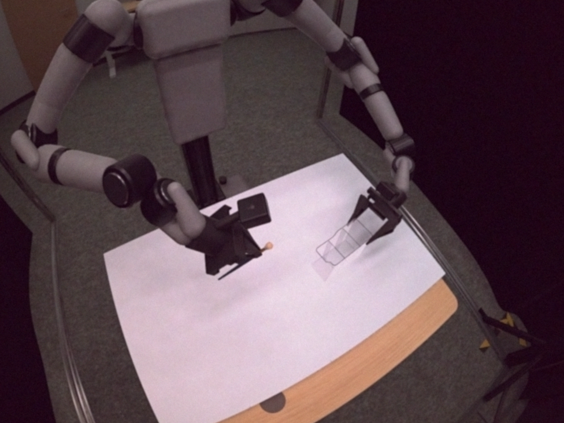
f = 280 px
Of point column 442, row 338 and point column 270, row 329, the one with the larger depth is point column 442, row 338.
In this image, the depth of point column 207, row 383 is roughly 49 cm.
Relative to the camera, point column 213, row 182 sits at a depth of 109 cm.
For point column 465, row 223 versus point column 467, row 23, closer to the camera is point column 467, row 23.
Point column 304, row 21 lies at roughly 51 cm from the camera.
